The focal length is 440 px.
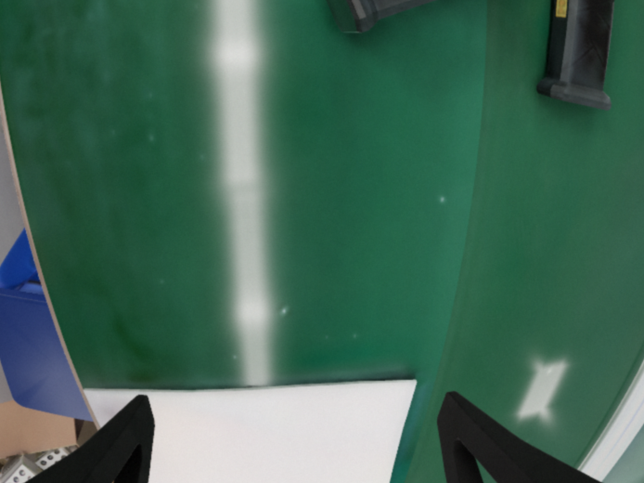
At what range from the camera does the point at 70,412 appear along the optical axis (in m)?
0.705

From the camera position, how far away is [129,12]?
0.233m

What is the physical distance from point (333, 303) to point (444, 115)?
168mm

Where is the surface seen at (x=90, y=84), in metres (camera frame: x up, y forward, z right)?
(0.106, 0.250, -0.153)

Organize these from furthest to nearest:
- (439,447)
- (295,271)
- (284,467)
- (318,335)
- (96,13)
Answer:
(439,447)
(284,467)
(318,335)
(295,271)
(96,13)

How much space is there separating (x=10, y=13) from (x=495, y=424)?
1.137 ft

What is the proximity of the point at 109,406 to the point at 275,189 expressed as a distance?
0.276m

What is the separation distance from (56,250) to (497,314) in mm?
402

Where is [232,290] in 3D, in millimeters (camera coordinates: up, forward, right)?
(-38, 334, -70)

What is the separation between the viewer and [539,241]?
37.3cm

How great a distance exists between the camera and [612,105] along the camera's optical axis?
32.1 cm

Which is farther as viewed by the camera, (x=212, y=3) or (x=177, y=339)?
(x=177, y=339)

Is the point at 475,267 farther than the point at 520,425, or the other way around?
the point at 520,425

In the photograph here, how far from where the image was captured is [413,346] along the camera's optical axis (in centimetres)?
38.4

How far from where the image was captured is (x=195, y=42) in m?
0.249

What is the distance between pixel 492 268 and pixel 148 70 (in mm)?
325

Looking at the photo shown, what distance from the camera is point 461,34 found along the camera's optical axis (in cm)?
26.7

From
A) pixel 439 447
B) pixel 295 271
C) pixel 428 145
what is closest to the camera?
pixel 428 145

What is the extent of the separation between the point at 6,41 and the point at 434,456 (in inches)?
24.38

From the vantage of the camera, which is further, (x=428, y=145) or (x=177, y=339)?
(x=177, y=339)

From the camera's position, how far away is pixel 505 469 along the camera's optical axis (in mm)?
87

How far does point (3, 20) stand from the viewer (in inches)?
8.53

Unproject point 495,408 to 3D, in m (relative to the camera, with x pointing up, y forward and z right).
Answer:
(-0.199, 0.475, 0.213)
